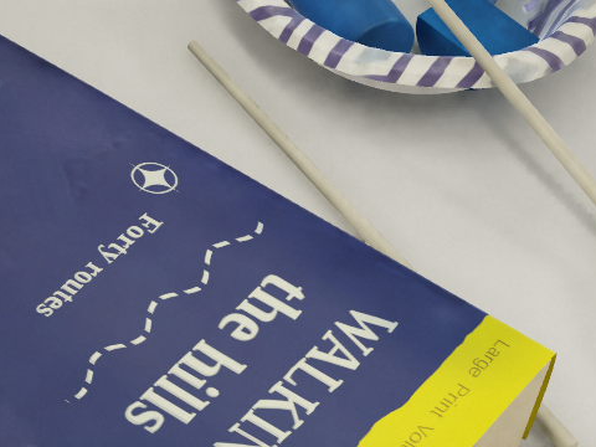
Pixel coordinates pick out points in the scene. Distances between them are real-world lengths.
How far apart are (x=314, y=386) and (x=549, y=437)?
0.10 m

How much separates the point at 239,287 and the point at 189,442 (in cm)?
7.0

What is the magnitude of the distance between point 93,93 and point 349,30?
11.8 cm

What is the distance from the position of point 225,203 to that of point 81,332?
0.259 ft

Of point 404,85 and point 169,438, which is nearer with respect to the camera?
point 169,438

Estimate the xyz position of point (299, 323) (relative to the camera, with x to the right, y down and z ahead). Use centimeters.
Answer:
(0.1, 3.0, 89.3)

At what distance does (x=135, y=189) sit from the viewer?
92.3 centimetres

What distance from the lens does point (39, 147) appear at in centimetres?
93.0

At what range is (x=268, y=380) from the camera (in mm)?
873

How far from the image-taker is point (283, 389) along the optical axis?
871 millimetres

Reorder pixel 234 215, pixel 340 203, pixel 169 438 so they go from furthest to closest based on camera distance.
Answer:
1. pixel 340 203
2. pixel 234 215
3. pixel 169 438

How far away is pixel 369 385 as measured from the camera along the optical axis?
879 mm

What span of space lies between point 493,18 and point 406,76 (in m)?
0.07

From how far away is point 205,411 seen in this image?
0.86 meters

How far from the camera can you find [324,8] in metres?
1.04

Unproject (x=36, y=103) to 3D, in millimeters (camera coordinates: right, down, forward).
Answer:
(-84, -39, 945)

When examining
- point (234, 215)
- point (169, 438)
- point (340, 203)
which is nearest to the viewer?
point (169, 438)

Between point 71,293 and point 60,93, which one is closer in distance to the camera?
point 71,293

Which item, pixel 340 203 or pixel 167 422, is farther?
pixel 340 203

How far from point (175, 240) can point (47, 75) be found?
0.274 feet

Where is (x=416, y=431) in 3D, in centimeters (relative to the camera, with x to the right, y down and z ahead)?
(3.5, 6.2, 86.9)

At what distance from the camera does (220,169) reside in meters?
0.94

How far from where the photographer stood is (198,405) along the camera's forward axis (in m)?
0.86
